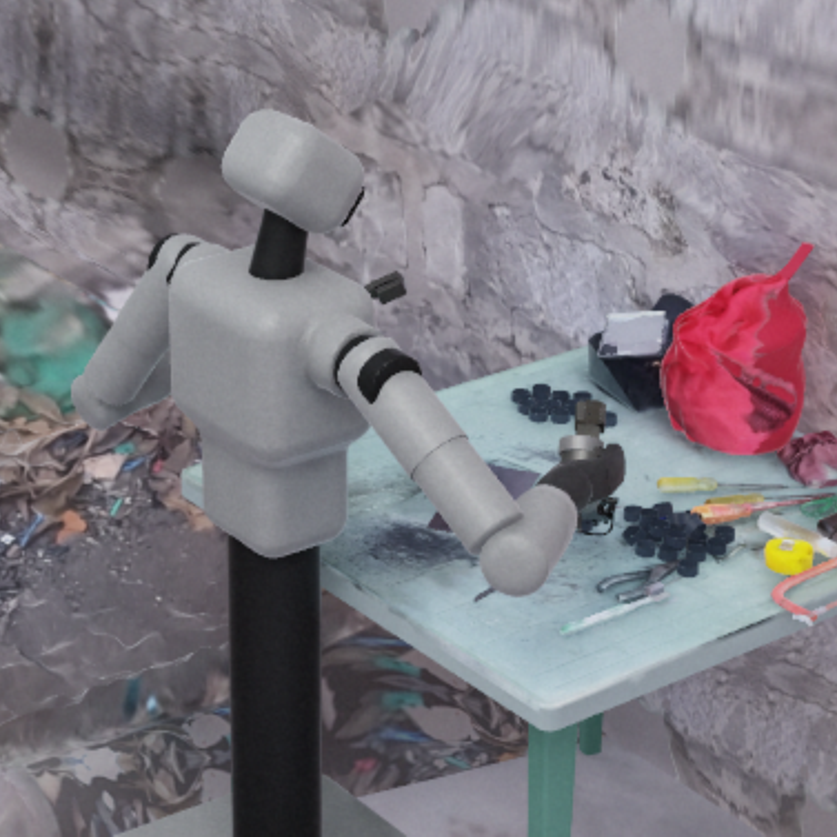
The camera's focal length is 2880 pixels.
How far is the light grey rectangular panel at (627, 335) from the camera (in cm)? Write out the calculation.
Actual size ≈ 9.7 cm
Endpoints: (601, 335), (661, 335)
Apparent size = 661 - 601 = 60 px
Distance from the camera = focal length * actual size / apparent size = 2880 * 9.7 / 60 = 465.6 cm
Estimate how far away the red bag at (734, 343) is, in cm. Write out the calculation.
Actual size ≈ 26.8 cm
Endpoints: (728, 452), (738, 277)
Apparent size = sqrt((738 - 728)^2 + (452 - 277)^2) = 175 px
Distance from the camera = focal length * actual size / apparent size = 2880 * 26.8 / 175 = 441.1 cm
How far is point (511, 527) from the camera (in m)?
3.553
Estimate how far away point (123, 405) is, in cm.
421.5
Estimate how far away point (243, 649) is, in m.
3.997
